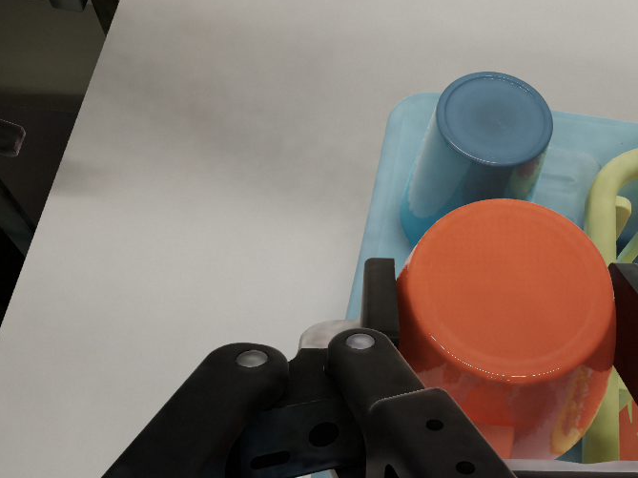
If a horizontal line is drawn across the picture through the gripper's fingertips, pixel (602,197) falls above it.
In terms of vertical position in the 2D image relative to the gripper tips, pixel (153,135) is further up.
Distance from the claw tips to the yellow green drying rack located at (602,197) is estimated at 7.7 centimeters.
